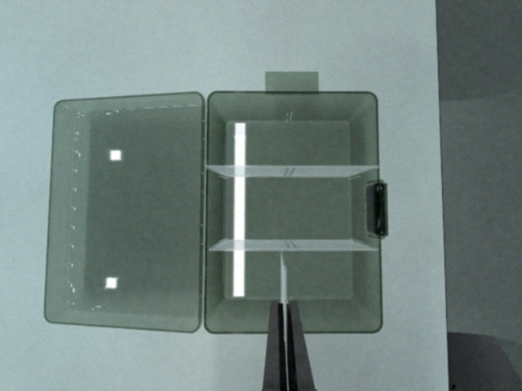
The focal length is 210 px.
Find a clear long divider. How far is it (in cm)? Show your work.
Position in the image: (324, 247)
Edges: (213, 245), (370, 245)
Size in the image = 370 - 213 = 157 px
Real size: about 11.2 cm
Distance from the camera = focal length * real size / size in the image = 210 * 11.2 / 157 = 15.0 cm
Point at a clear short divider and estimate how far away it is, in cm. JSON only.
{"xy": [285, 289], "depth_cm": 10.0}
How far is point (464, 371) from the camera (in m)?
0.53
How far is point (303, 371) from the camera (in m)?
0.09
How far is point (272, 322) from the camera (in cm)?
10.7
